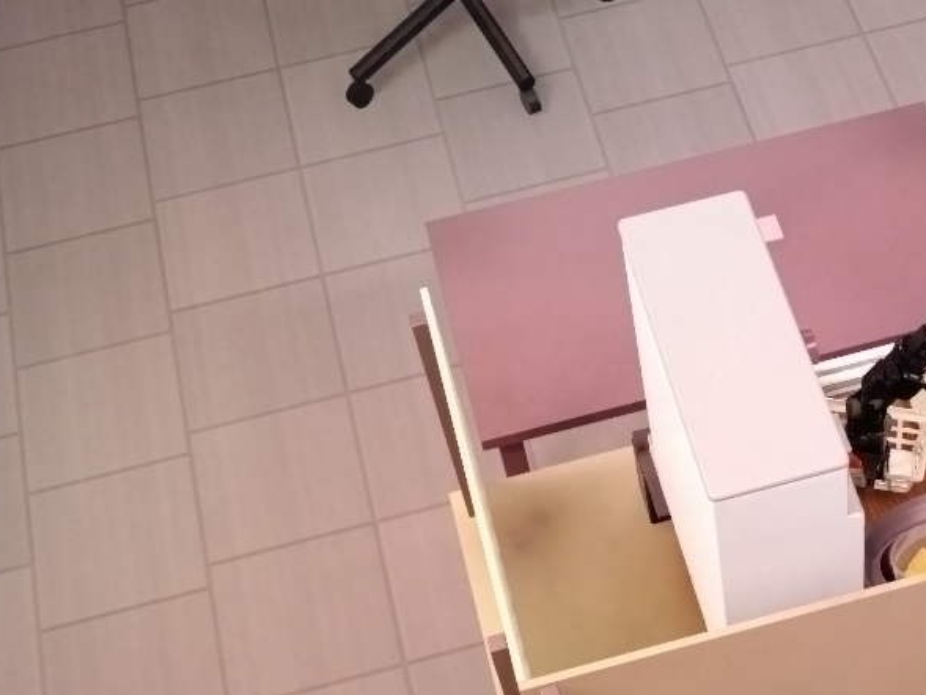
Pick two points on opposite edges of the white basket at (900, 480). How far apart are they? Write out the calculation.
Actual size: about 10.3 cm
Opposite edges: (898, 491), (911, 410)
Size in the image = sqrt((911 - 898)^2 + (491 - 410)^2) = 82 px
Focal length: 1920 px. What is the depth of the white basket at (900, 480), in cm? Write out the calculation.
Depth = focal length * actual size / size in the image = 1920 * 10.3 / 82 = 241.2 cm
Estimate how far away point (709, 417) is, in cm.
189.9
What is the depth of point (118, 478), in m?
3.556
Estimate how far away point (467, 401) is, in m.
3.614
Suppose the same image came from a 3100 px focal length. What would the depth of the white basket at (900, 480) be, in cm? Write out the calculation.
Depth = focal length * actual size / size in the image = 3100 * 10.3 / 82 = 389.4 cm
